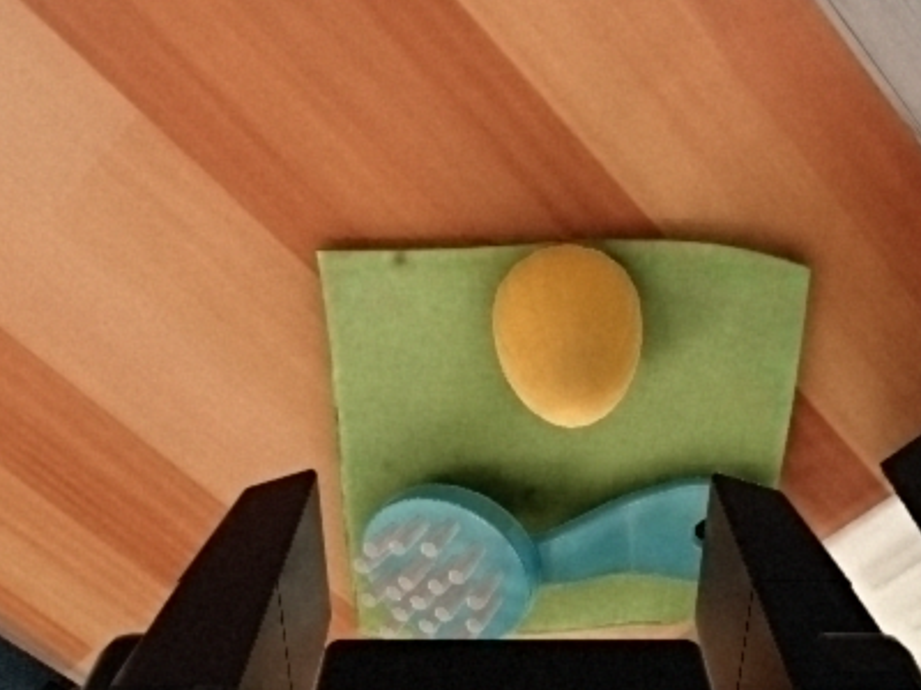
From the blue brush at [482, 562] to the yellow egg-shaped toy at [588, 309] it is 0.07 m.
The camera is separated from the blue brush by 0.23 m.
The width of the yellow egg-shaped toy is 0.03 m.
